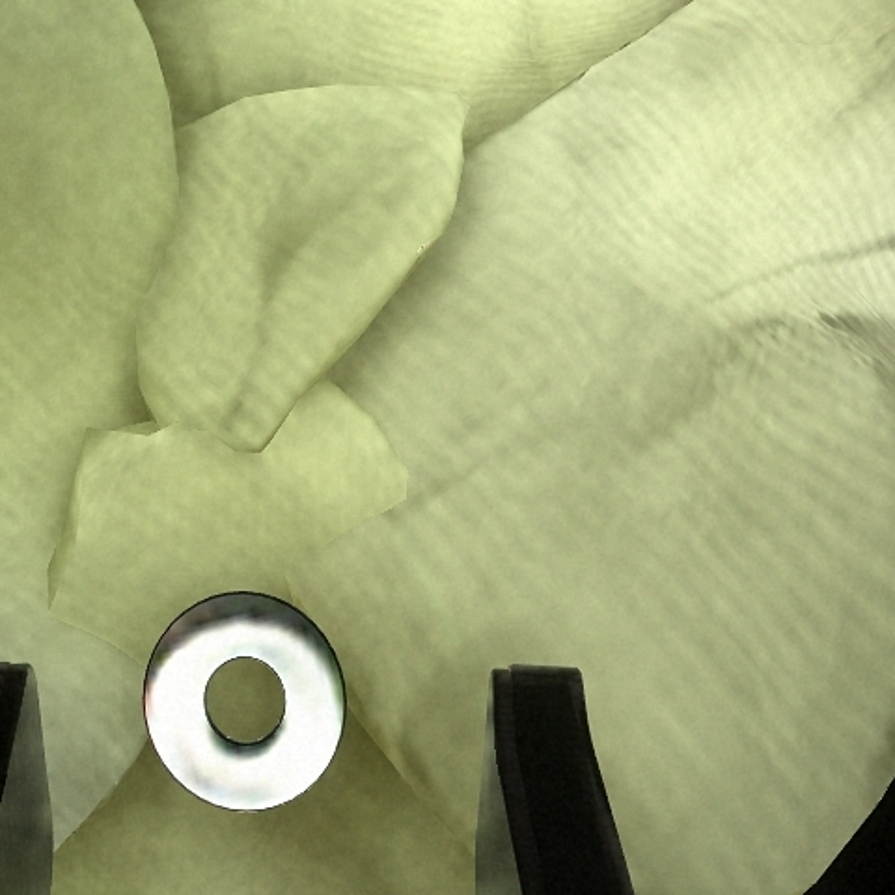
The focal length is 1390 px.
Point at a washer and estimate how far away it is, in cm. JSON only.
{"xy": [252, 623], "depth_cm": 14.0}
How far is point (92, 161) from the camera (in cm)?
14.9
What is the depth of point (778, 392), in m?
0.148
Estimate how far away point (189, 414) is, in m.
0.155
